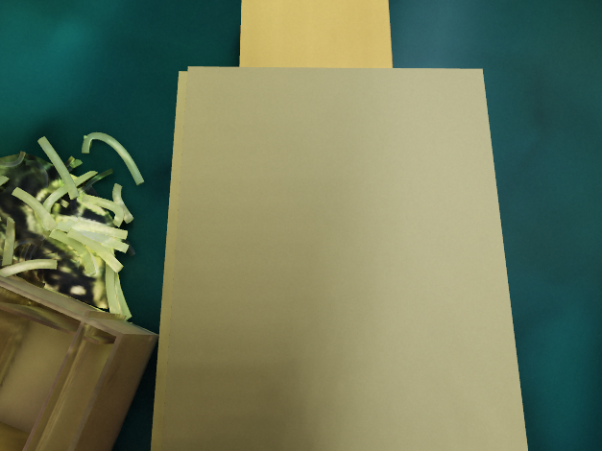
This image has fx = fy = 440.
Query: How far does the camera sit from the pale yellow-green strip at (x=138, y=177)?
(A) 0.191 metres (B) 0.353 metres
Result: B
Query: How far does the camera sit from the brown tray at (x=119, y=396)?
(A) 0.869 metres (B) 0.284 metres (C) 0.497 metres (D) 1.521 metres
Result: B
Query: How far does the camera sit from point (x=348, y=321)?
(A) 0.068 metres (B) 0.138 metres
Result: A
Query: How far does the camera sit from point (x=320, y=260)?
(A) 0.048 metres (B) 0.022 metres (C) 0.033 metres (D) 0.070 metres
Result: D
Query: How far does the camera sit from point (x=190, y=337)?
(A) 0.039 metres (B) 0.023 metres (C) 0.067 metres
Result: C
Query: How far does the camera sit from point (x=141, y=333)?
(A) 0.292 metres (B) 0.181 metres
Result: A
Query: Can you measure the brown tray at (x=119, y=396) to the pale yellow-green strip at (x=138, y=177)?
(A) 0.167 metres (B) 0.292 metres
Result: A
